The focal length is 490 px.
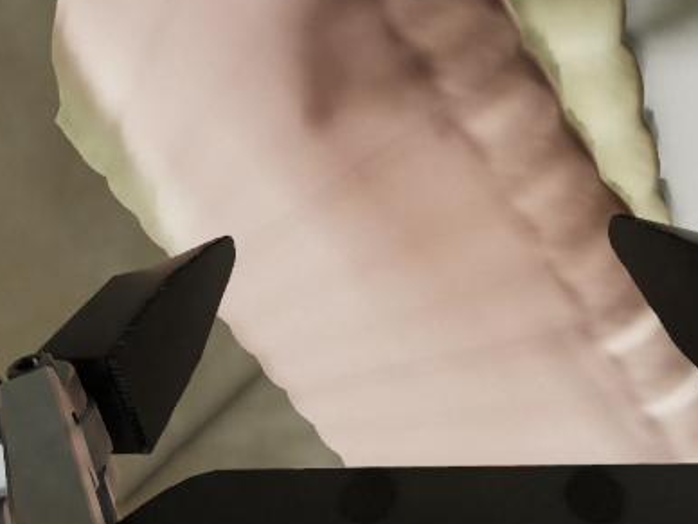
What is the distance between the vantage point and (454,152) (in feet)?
0.465

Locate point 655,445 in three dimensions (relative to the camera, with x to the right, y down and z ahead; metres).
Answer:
(0.106, 0.063, 0.169)

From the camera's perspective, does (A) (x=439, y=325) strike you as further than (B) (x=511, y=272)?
Yes

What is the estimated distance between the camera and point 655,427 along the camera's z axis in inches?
6.42

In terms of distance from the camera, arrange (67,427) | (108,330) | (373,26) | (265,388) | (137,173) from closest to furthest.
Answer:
(67,427), (108,330), (373,26), (137,173), (265,388)

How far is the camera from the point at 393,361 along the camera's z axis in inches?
8.54

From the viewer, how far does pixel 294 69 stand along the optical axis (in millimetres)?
154

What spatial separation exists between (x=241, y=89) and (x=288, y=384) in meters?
0.175

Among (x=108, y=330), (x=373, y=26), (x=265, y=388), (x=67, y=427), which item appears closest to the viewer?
(x=67, y=427)

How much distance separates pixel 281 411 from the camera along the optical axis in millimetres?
443

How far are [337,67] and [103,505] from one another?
126mm

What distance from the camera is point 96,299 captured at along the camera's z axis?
0.087 m

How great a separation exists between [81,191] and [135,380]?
0.305m

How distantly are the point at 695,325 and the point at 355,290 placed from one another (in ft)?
0.419

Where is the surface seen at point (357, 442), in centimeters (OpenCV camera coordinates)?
(0.5, 10.2, 27.7)

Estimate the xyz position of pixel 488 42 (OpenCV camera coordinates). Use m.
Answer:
(0.039, -0.061, 0.136)

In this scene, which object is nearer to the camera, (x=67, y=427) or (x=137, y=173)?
(x=67, y=427)

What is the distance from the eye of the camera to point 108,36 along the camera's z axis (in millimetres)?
193

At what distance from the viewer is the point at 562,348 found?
0.540 ft

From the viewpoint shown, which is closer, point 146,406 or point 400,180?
point 146,406

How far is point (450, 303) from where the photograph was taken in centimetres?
17.8

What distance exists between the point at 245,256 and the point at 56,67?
0.418 feet

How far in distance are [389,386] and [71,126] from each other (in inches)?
8.39
